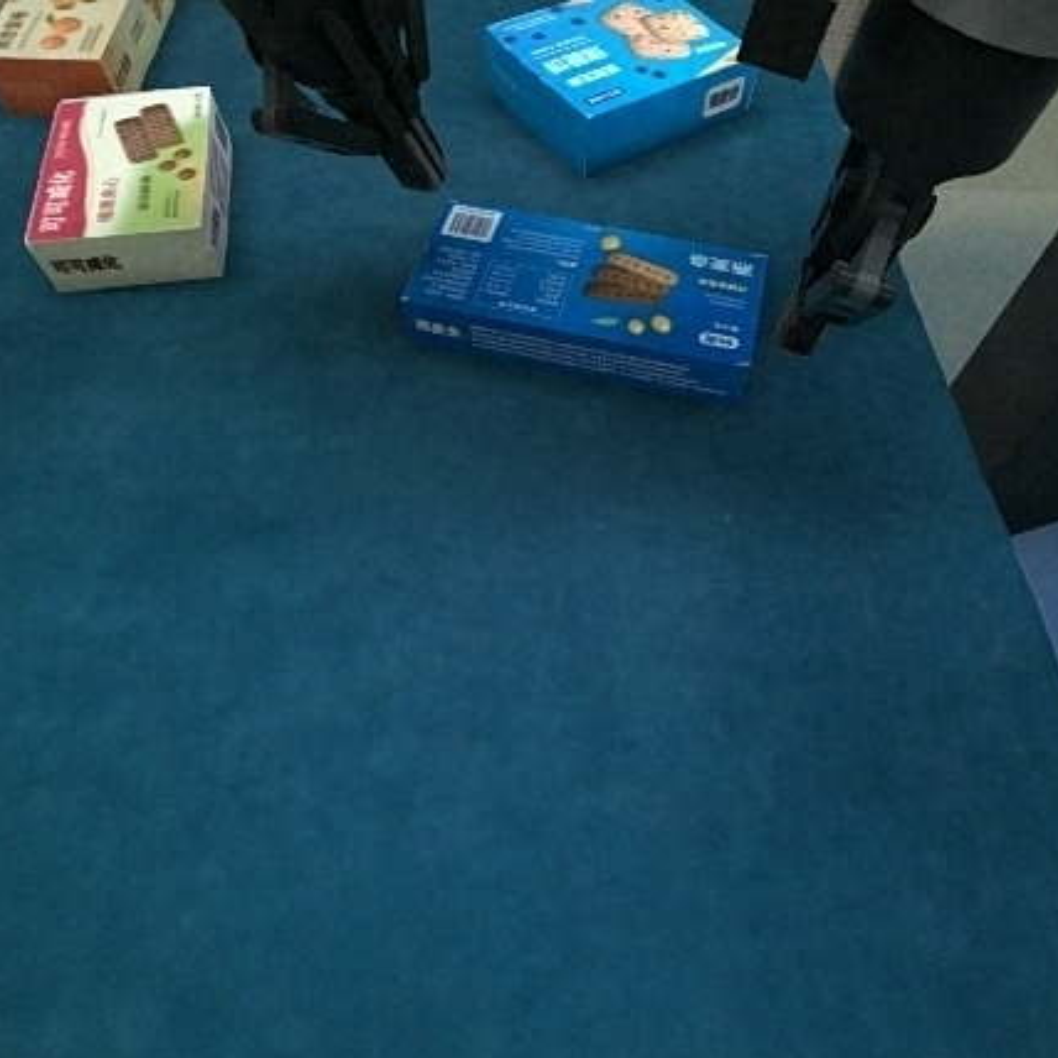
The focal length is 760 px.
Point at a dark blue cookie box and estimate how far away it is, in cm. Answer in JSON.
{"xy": [668, 344], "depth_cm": 44.1}
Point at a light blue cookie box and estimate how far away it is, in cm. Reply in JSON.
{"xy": [569, 82], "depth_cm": 55.4}
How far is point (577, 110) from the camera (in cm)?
53.9
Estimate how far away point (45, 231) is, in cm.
46.6
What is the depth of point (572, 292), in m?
0.459
